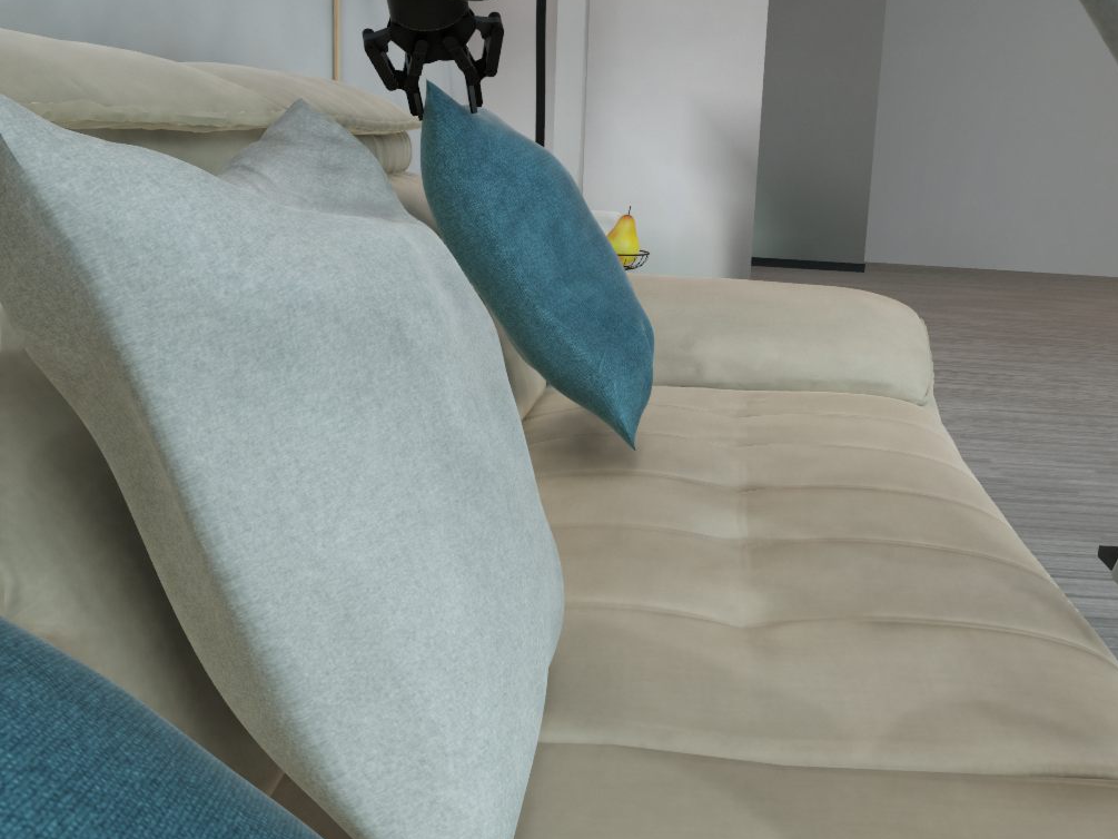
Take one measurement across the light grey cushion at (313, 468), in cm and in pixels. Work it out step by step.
Actual size: about 21.3 cm
Endpoints: (151, 561), (503, 362)
Size in pixels = sqrt((503 - 151)^2 + (561 - 362)^2) = 404 px
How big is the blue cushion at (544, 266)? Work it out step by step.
Actual size: about 40.0 cm
Endpoints: (426, 81), (640, 417)
Size in pixels = sqrt((640 - 426)^2 + (417 - 81)^2) = 398 px
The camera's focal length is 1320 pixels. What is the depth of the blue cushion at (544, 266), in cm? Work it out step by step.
Distance from the camera = focal length * actual size / size in pixels = 1320 * 40.0 / 398 = 132.7 cm
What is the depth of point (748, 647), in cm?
96.6
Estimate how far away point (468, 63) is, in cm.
129.8
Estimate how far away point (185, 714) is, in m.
0.662
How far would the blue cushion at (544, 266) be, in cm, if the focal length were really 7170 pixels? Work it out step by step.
Distance from the camera = focal length * actual size / size in pixels = 7170 * 40.0 / 398 = 720.6 cm
